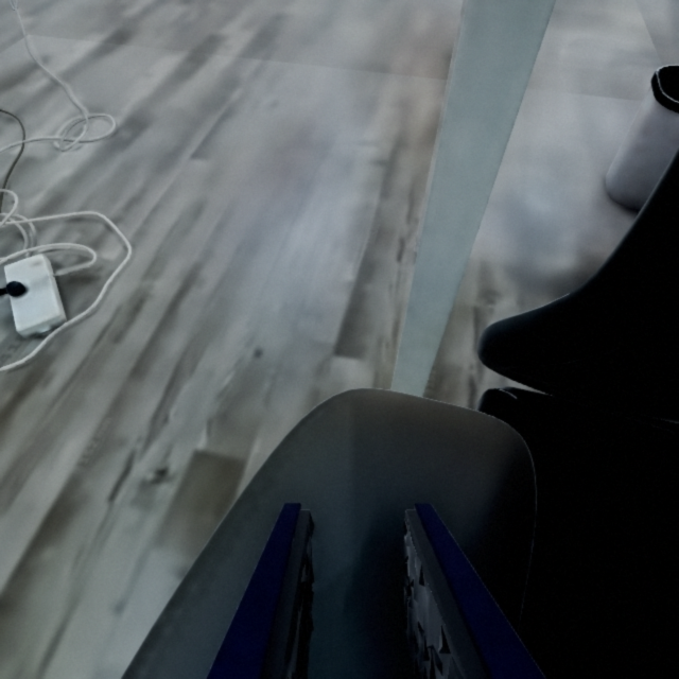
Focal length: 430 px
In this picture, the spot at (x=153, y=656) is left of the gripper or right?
Left
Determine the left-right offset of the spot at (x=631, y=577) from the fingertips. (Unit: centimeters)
Right: 18.7 centimeters
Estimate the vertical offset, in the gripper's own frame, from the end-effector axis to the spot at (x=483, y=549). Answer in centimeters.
Down: 1.1 centimeters
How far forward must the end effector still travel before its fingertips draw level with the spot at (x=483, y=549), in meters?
0.029 meters
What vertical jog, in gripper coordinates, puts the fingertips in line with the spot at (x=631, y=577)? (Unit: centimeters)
Down: 11.0 centimeters
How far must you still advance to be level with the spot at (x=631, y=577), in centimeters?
18.7 centimeters
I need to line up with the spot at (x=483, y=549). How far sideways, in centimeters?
Right: 3.6 centimeters
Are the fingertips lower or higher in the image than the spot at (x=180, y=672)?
Higher
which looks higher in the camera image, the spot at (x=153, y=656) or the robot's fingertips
The robot's fingertips
